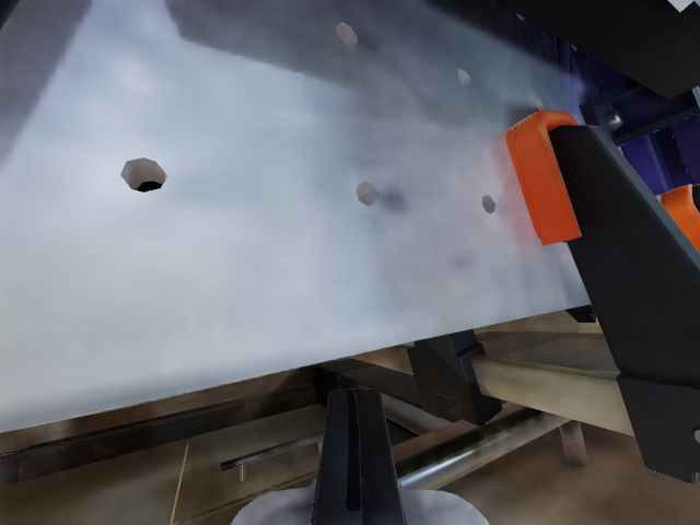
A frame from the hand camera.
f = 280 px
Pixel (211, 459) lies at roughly 499 mm from the camera.
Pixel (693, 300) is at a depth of 68 mm.
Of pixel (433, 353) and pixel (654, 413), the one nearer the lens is pixel (654, 413).
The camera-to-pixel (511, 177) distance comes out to 87 mm.
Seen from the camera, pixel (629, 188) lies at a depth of 73 mm.
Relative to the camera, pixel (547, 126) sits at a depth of 86 mm.
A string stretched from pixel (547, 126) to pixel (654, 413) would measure 88 mm.
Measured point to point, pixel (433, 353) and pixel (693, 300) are 97 mm apart.
